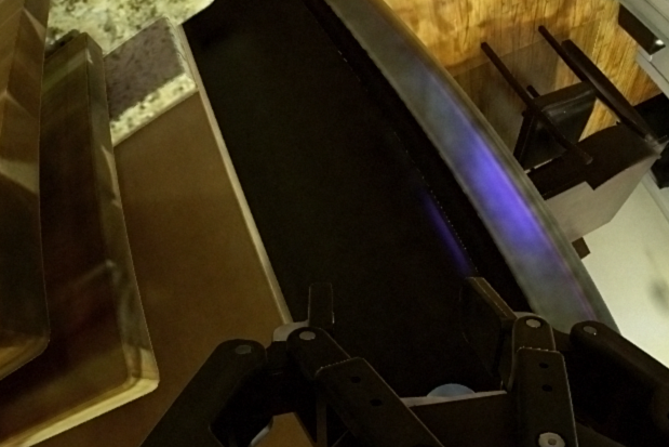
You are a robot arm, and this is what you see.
Input: What two moves in the plane at right angles to the fingers would put the TCP in line with point 9,114? (in millimeters)
Output: 162 millimeters to the left, 81 millimeters up.
Input: Which of point 453,292 and point 110,350 is closer to the fingertips?
Output: Point 453,292.
Input: For alignment with the steel fridge door at 561,268, would you move the gripper left or right?
Output: Right.
